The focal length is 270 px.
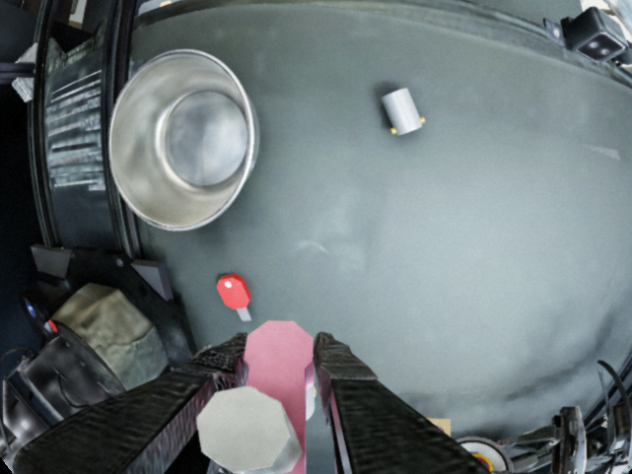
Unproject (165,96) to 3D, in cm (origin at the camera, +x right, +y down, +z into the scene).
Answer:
(-12.0, -11.0, 17.2)

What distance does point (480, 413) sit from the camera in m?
0.286

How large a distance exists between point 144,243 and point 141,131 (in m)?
0.112

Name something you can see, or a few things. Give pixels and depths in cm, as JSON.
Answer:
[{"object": "metal bowl", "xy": [164, 163], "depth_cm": 19.9}, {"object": "key", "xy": [238, 295], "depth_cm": 23.0}, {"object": "pink crank-shaped bracket", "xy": [281, 358], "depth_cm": 7.2}, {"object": "silver cylinder", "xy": [402, 107], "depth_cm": 15.3}]

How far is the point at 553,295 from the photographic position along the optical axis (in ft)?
0.689

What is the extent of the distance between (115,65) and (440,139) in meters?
0.274

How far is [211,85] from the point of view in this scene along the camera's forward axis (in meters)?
0.174

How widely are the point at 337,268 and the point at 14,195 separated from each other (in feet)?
1.434

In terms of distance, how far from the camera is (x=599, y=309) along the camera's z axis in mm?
212

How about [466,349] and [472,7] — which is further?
[466,349]

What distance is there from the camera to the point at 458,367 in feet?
0.823

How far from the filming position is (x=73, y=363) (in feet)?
0.531

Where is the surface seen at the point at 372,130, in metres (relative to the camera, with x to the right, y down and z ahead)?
(0.039, -0.075, 0.178)

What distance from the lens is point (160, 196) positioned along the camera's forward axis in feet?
0.619

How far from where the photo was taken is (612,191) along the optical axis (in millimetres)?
162

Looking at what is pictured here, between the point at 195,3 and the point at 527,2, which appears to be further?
the point at 527,2

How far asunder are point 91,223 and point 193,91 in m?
0.195

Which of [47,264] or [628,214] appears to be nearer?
[628,214]
